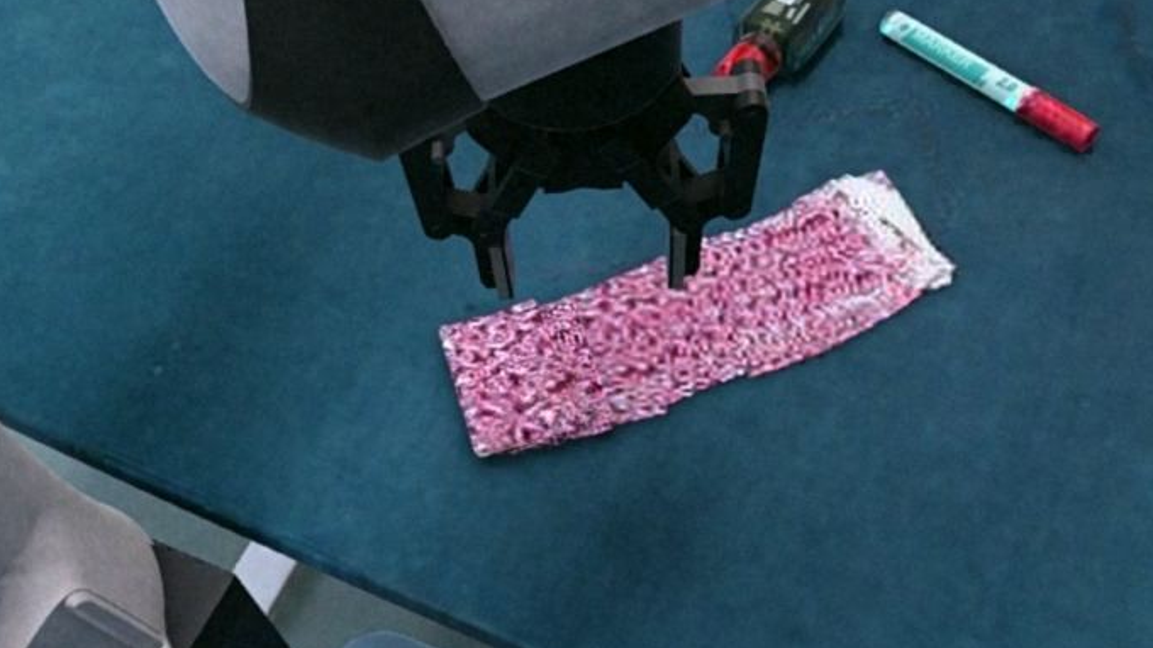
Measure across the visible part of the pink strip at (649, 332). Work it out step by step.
True size ≈ 6.4 cm
Edges: (595, 367), (689, 308)
Apparent size = √((689 − 595)² + (367 − 308)²) = 111 px
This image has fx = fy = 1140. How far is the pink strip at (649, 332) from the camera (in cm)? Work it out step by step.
Distance from the camera = focal length × true size / apparent size = 1140 × 6.4 / 111 = 65.7 cm
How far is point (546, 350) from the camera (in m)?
0.61
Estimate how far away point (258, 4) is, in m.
0.19
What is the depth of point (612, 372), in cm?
61.0
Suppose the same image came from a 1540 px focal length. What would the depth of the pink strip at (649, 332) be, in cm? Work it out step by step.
Distance from the camera = focal length × true size / apparent size = 1540 × 6.4 / 111 = 88.8 cm
